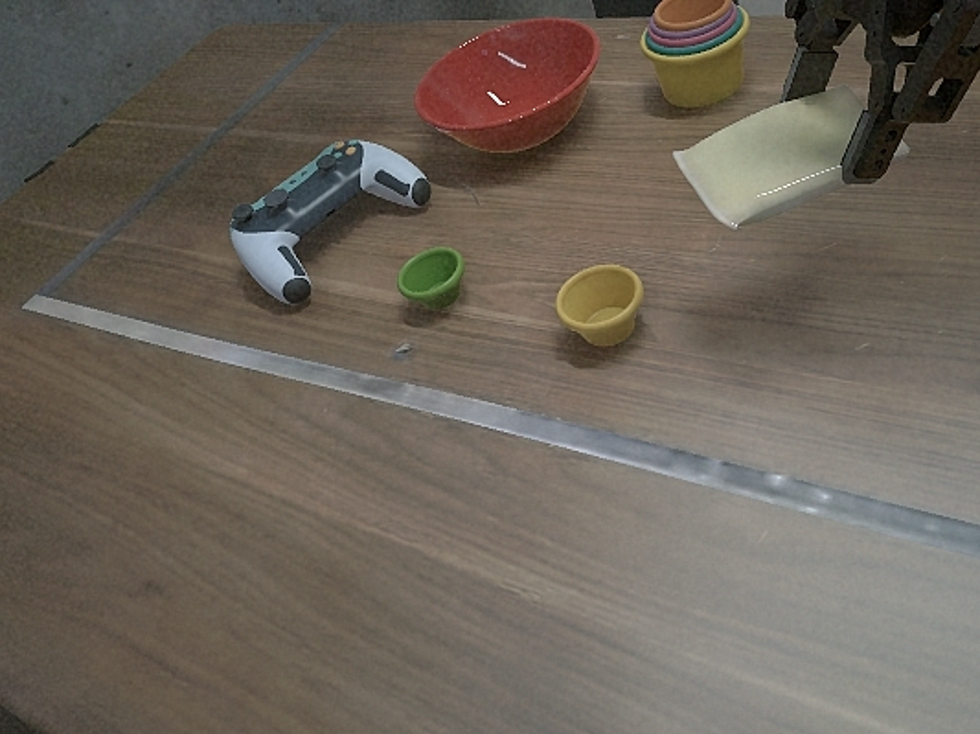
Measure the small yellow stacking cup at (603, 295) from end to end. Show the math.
True size ~ 5.3 cm
Edge pixels: (583, 336), (619, 265)
Size in pixels = sqrt((619 - 583)**2 + (336 - 265)**2) = 80 px
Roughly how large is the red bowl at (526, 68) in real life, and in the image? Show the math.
True size ~ 15.1 cm
Edge pixels: (435, 126), (600, 44)
Size in pixels = sqrt((600 - 435)**2 + (126 - 44)**2) = 184 px
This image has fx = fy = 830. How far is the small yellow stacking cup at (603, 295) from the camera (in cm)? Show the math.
Depth = focal length * true size / size in pixels = 830 * 5.3 / 80 = 55.0 cm
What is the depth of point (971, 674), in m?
0.350
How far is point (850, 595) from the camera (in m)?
0.386
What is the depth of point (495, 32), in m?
0.751
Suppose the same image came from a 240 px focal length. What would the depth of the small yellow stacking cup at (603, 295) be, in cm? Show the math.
Depth = focal length * true size / size in pixels = 240 * 5.3 / 80 = 15.9 cm
